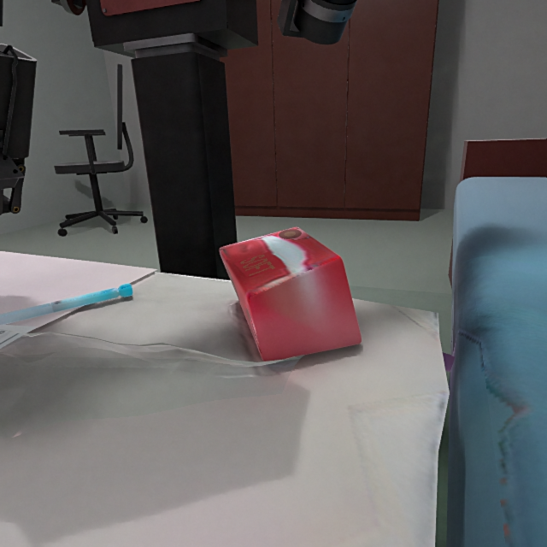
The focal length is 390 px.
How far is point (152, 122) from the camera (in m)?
0.840
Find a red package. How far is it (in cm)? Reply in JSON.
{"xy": [283, 311], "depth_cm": 28.2}
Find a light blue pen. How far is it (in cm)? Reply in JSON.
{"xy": [40, 310], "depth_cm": 37.1}
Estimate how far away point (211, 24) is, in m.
0.734
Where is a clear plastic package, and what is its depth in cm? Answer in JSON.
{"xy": [64, 385], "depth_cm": 20.7}
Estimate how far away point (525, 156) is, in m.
1.410
